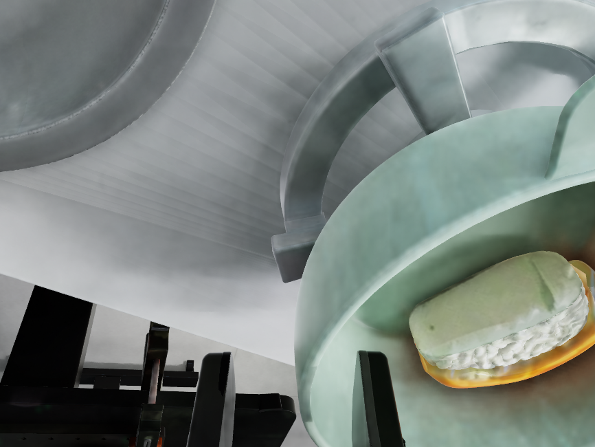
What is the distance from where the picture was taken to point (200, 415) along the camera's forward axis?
0.322ft

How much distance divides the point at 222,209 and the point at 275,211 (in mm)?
19

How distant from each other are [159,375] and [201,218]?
41.0 centimetres

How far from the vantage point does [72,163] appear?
0.15m

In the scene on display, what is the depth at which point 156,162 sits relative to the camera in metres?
0.16

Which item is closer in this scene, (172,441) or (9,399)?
(9,399)

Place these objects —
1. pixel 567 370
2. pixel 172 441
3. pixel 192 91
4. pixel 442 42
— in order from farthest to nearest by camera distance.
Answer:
pixel 172 441 > pixel 567 370 > pixel 192 91 > pixel 442 42

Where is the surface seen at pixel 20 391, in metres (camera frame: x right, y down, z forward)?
(-0.271, 0.164, 0.469)

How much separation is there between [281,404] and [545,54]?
0.47 m

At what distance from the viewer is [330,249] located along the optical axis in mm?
109

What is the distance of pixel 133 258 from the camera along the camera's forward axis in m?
0.18

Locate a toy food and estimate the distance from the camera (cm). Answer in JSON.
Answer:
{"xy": [495, 322], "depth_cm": 14.7}

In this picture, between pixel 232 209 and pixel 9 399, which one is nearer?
pixel 232 209

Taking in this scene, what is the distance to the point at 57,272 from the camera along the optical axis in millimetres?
183

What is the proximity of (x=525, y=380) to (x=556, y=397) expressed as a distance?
0.42 inches

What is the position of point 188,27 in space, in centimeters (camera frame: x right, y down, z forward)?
(-3.0, -5.4, 13.1)

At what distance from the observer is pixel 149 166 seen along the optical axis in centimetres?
16.0

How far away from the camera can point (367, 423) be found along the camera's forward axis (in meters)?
0.10
